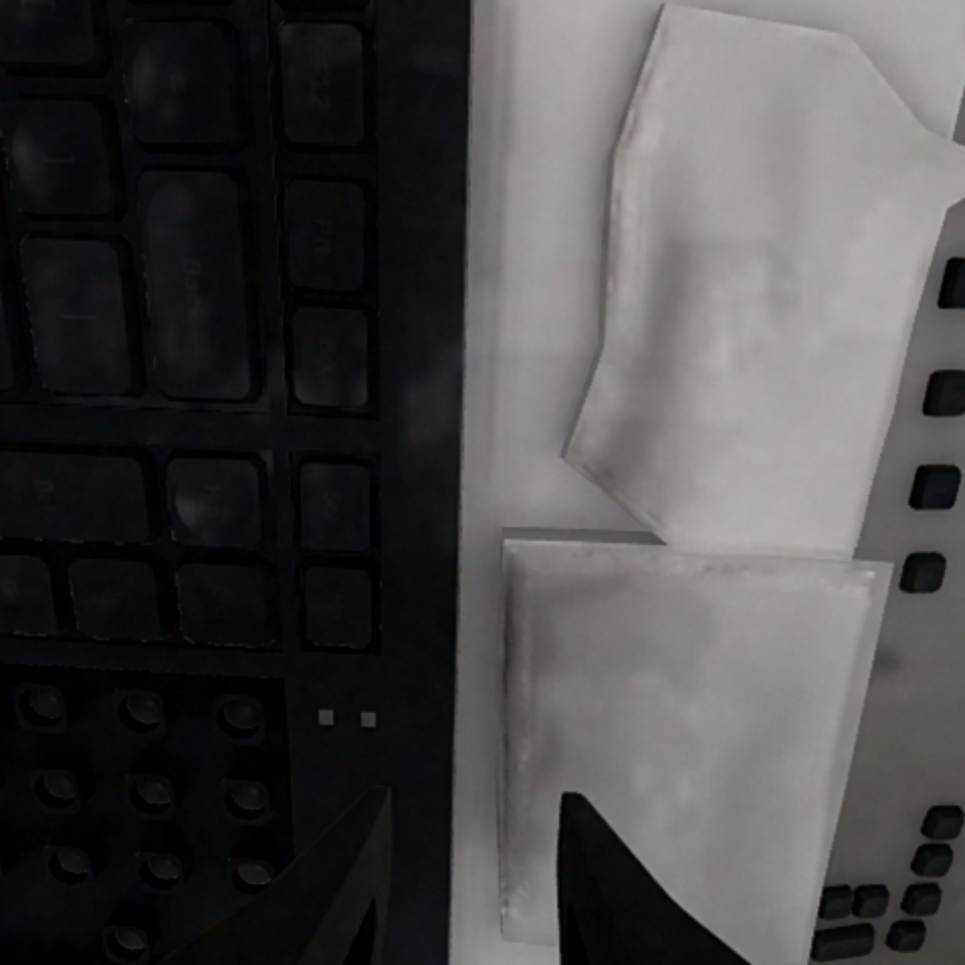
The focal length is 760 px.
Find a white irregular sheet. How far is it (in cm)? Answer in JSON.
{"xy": [764, 188], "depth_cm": 11.7}
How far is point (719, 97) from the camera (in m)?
0.113
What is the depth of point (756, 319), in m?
0.122
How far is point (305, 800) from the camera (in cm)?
14.8
